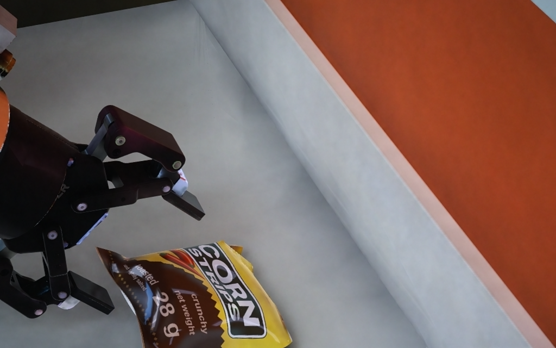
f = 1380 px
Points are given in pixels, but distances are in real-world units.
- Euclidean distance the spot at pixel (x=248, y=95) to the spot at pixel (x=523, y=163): 44.8 centimeters
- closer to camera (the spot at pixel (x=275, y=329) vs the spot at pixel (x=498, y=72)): the spot at pixel (x=498, y=72)
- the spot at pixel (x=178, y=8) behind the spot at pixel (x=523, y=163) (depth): 53.2 centimeters
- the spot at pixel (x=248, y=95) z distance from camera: 120.4 centimeters
